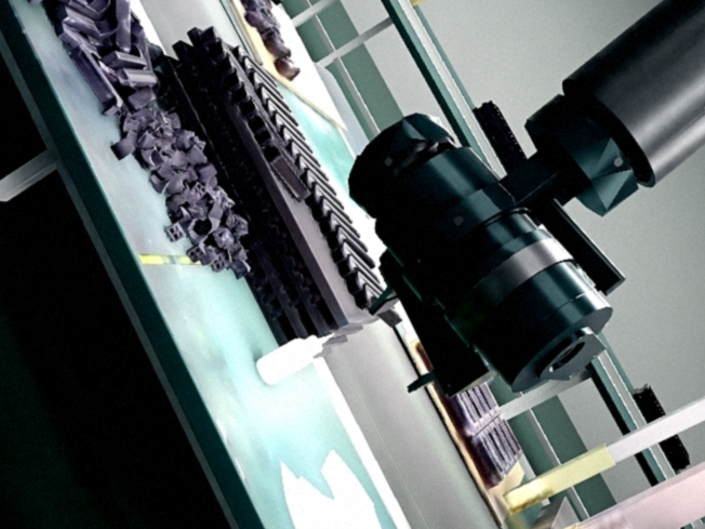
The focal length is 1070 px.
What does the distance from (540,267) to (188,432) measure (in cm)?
208.4

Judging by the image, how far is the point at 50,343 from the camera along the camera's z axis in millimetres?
2503

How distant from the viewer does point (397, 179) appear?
507 millimetres

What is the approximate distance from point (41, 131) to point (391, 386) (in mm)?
1178

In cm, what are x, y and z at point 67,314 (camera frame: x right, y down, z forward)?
(-70.4, 12.3, 263.9)

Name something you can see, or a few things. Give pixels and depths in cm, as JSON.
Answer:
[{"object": "dark tray", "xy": [324, 265], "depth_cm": 154.3}]

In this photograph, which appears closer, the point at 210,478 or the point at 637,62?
the point at 637,62

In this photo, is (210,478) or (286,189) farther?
(210,478)

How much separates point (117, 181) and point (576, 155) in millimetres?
920

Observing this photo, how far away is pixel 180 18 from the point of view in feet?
6.329

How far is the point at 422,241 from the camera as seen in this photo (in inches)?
19.21

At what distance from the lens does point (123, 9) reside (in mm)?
1479

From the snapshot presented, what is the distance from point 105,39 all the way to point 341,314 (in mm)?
506

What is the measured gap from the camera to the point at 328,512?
4.424ft

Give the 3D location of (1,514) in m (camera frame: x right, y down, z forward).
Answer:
(-0.671, 0.478, 2.049)

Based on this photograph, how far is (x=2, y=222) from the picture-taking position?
2.585 meters

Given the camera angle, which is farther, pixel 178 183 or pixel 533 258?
pixel 178 183

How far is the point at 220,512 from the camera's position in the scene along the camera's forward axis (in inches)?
111.11
